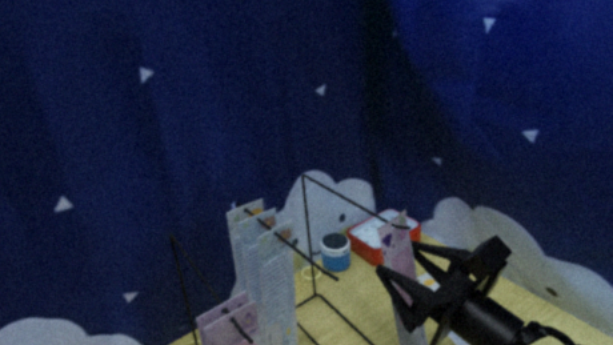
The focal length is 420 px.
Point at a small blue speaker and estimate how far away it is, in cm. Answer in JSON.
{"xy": [340, 260], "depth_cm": 83.7}
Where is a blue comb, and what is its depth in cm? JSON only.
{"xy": [277, 323], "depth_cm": 58.8}
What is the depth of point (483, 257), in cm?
41.6
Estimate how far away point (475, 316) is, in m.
0.451
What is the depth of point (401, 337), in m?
0.551
